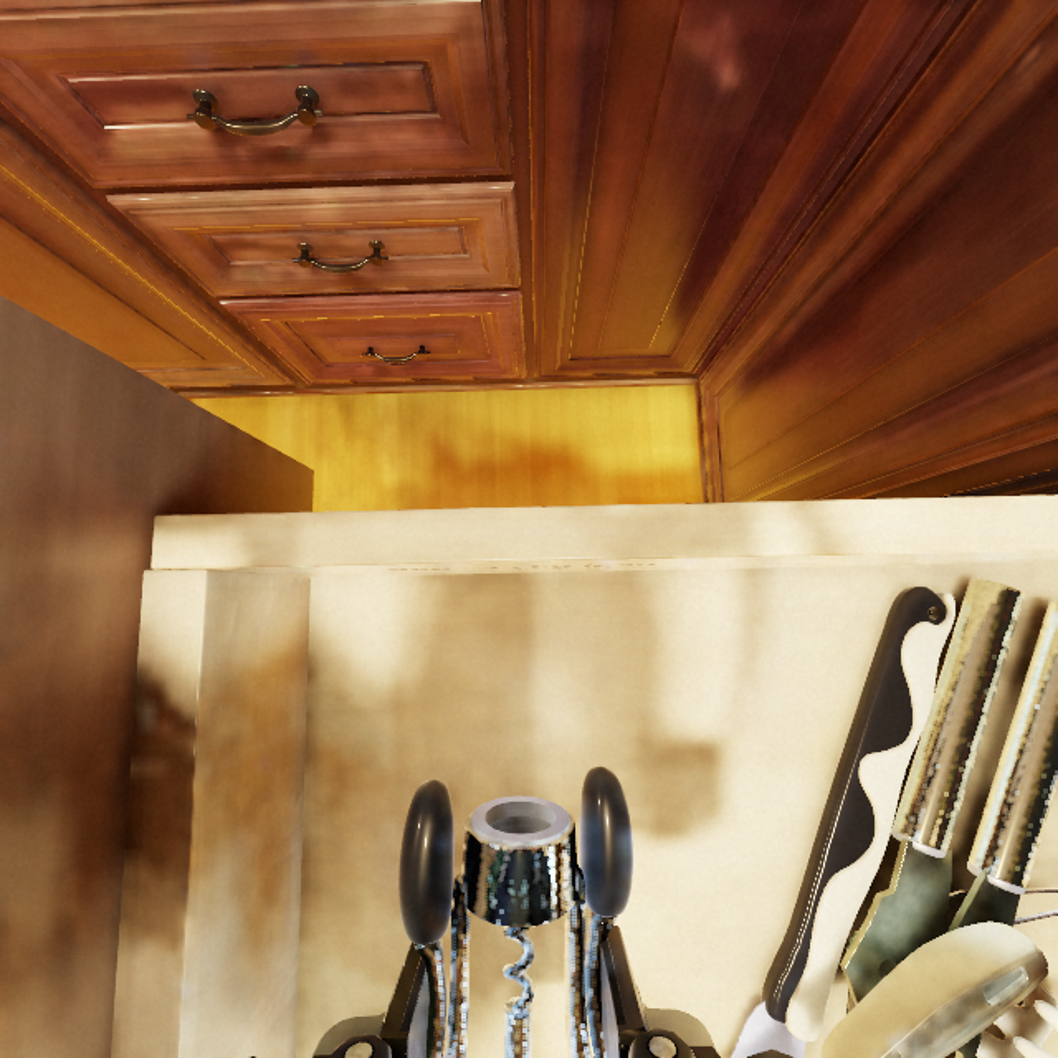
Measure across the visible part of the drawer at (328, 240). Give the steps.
True size ≈ 36.6 cm
Opposite edges: (158, 246), (517, 234)
Apparent size = √((517 − 158)² + (246 − 234)²) = 359 px
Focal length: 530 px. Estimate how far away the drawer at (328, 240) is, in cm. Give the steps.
Depth = focal length × true size ÷ apparent size = 530 × 36.6 ÷ 359 = 54.0 cm
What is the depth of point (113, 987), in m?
0.133
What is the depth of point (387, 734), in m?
0.205
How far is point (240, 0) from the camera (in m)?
0.322
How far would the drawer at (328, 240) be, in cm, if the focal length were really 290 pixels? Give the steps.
Depth = focal length × true size ÷ apparent size = 290 × 36.6 ÷ 359 = 29.6 cm
